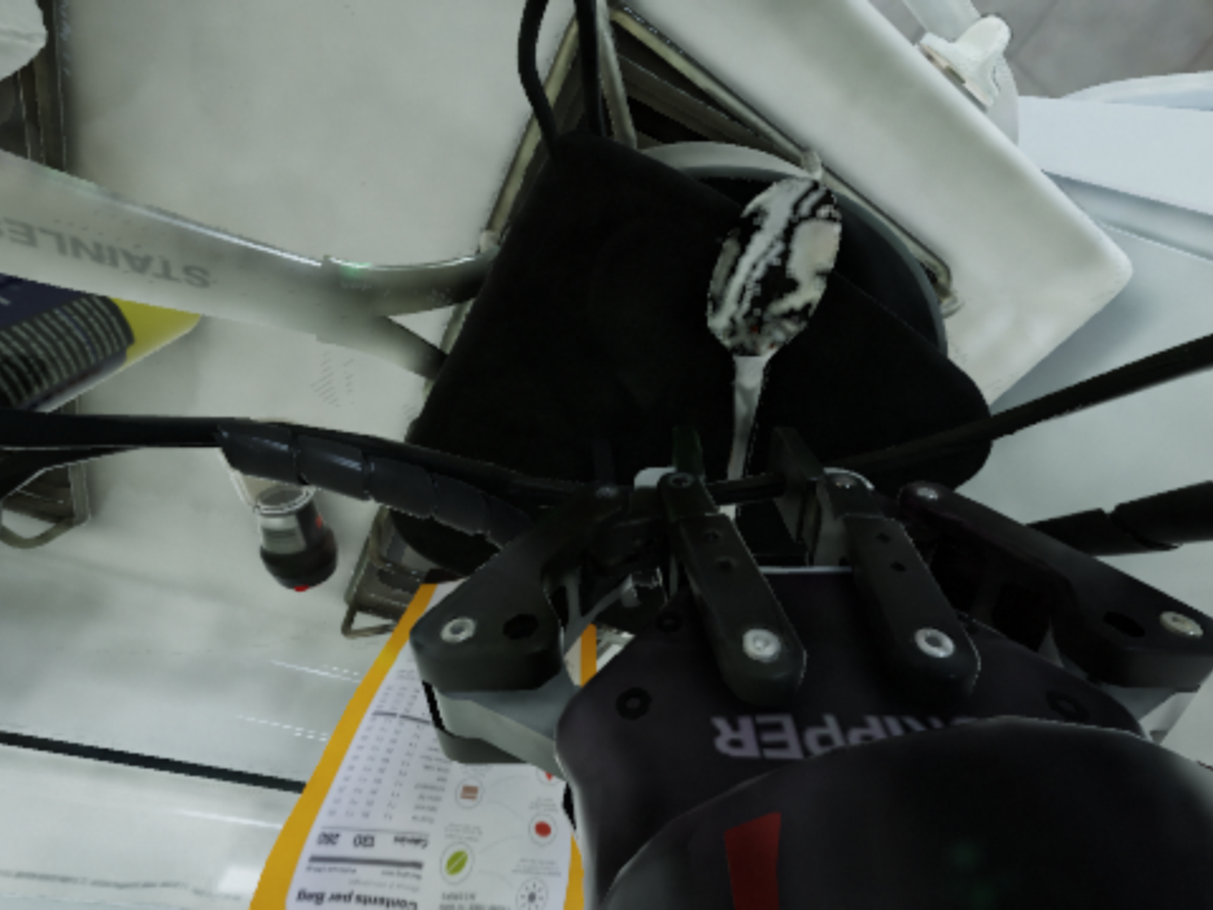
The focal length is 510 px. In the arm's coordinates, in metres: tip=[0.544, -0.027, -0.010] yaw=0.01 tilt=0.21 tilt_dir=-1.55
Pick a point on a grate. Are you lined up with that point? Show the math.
Grate: at (420, 575)
Spot straight below the gripper: (725, 434)
Offset right in the picture: about -0.179 m
Offset up in the picture: about -0.174 m
Picture right, in the arm's axes = (cos(yaw), sin(yaw)) = (cos(0.01), sin(0.01)) = (1.000, 0.010)
Picture up, in the arm's axes = (-sin(yaw), cos(yaw)) = (-0.010, 1.000)
Move = offset right * picture right + offset up * picture up = -0.179 * (1.000, 0.010) + (-0.174) * (-0.010, 1.000) = (-0.177, -0.176) m
Target = tip + move = (0.544, -0.027) + (-0.177, -0.176) = (0.367, -0.203) m
Length of the move = sqrt((-0.177)^2 + (-0.176)^2) = 0.250 m
Lined up (within 0.02 m)? 0.250 >= 0.02, so no
